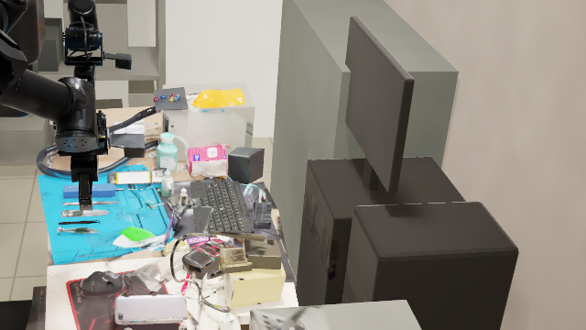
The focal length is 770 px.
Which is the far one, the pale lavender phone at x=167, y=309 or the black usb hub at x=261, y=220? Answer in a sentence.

It would be the black usb hub.

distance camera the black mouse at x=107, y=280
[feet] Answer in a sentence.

I'd estimate 5.6ft.

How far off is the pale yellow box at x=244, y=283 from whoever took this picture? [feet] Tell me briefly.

About 5.5ft.

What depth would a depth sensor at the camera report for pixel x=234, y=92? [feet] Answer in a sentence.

It's 7.7ft away.

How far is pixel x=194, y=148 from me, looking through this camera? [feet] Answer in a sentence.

Pixel x=194, y=148 sits about 7.5ft away.

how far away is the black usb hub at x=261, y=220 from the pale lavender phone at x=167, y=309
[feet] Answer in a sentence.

I'd say 1.5ft.

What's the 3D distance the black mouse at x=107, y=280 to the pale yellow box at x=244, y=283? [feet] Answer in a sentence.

They're about 1.0ft apart.

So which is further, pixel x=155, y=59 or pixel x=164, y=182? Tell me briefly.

Pixel x=155, y=59, by depth.

